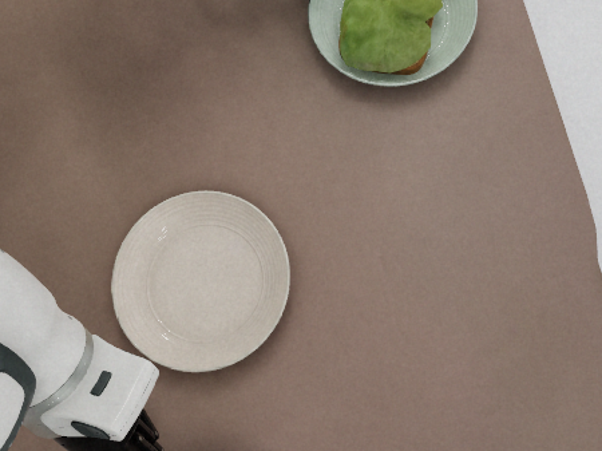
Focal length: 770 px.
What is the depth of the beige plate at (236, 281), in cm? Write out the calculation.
Actual size ≈ 19.9 cm
Opposite edges: (200, 191), (200, 371)
Size in pixels = 371 - 191 = 180 px
Distance = focal length · actual size / size in pixels = 770 · 19.9 / 180 = 85.1 cm
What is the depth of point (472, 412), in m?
0.799
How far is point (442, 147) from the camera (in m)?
0.886
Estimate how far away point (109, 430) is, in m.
0.587
